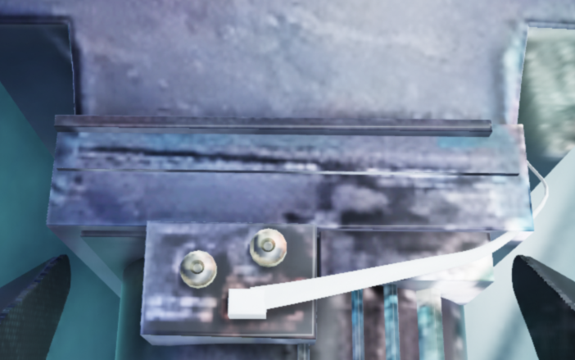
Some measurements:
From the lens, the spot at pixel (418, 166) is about 5in away.
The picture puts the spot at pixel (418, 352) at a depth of 5in.
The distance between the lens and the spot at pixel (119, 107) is 5in.
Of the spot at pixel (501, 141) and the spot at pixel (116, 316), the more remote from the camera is the spot at pixel (116, 316).
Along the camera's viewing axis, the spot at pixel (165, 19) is 5in out.
